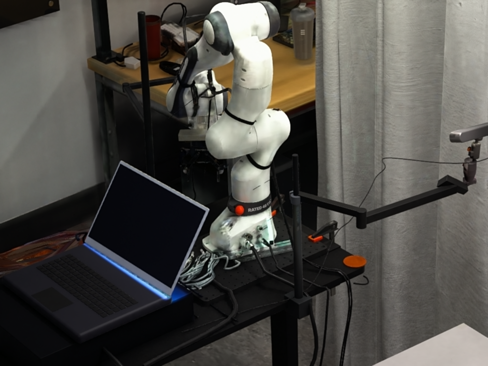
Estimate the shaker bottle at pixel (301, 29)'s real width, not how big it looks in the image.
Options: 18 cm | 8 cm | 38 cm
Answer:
8 cm
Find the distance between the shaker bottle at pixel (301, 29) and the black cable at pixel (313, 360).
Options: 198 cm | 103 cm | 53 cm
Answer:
198 cm
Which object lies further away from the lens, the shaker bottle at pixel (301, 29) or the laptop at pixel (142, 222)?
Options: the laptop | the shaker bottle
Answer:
the shaker bottle
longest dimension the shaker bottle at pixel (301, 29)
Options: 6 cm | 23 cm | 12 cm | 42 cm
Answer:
23 cm
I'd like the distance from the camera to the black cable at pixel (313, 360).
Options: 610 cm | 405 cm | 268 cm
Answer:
405 cm
